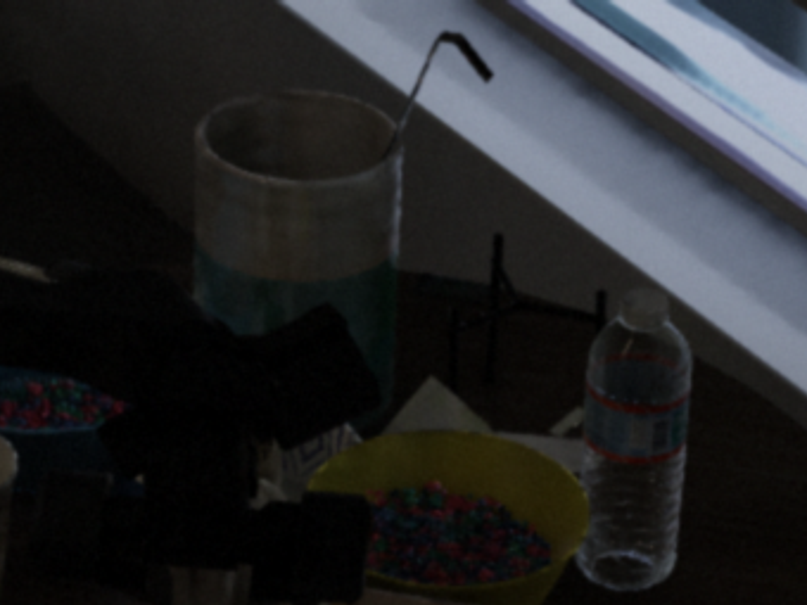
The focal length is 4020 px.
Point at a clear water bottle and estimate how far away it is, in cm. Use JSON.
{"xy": [623, 525], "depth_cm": 248.4}
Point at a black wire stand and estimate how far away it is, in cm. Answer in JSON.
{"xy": [504, 281], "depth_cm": 262.9}
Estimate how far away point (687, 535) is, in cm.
258.0
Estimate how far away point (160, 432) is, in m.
2.15
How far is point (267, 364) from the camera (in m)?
2.17
